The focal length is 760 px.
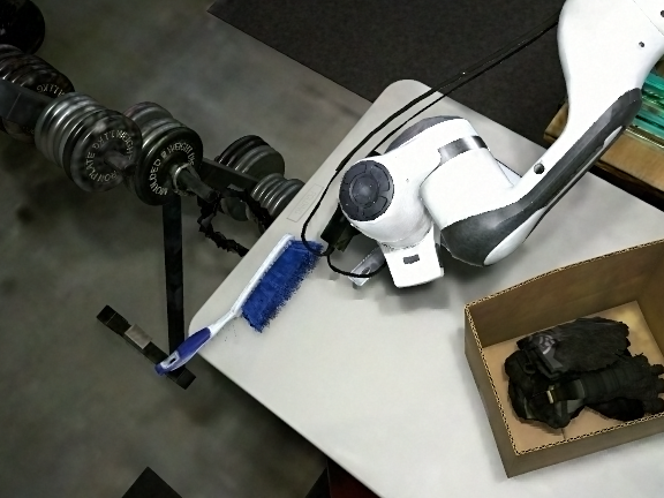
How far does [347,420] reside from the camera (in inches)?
44.16

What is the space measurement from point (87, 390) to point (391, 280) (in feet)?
4.21

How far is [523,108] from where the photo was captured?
227.9 cm

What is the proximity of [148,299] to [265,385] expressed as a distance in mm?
1163

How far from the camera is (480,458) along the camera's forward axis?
106.8 centimetres

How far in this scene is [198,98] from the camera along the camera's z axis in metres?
2.51

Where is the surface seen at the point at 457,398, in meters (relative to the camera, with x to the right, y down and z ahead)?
(0.183, 0.218, 1.108)

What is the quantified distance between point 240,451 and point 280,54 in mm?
1293

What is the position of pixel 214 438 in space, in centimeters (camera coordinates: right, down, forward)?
(-31.3, 50.7, 203.4)

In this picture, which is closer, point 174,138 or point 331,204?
point 331,204

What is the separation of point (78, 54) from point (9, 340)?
104.4 cm

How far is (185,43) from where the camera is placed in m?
2.62

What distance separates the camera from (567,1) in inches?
30.14

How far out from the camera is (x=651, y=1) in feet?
2.32

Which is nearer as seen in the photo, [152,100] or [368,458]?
[368,458]

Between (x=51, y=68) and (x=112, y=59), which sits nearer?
(x=51, y=68)

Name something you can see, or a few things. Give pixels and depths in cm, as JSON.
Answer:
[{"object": "glove", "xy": [545, 357], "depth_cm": 101.0}]

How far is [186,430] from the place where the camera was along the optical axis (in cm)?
205.7
